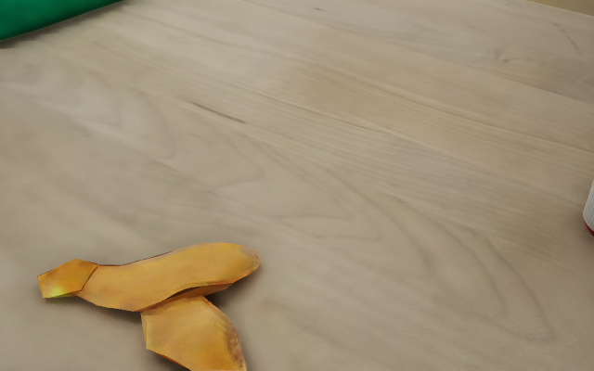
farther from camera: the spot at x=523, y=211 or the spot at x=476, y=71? The spot at x=476, y=71
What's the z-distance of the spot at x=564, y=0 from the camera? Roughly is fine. 0.71 m
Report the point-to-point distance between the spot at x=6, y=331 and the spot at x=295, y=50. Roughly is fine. 0.24 m
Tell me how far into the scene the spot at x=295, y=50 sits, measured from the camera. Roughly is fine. 0.41 m
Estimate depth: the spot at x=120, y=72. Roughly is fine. 0.40 m
